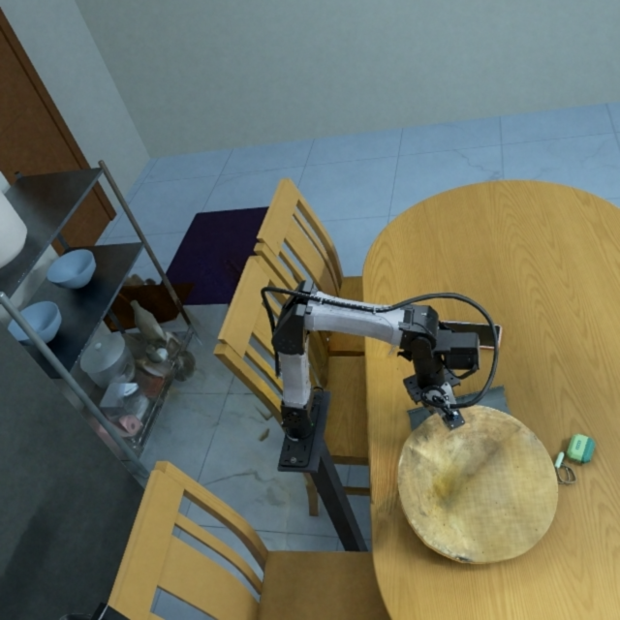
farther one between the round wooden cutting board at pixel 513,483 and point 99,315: point 99,315
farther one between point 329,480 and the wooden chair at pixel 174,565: point 329,480
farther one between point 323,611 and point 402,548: point 323,611
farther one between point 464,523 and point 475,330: point 475,330
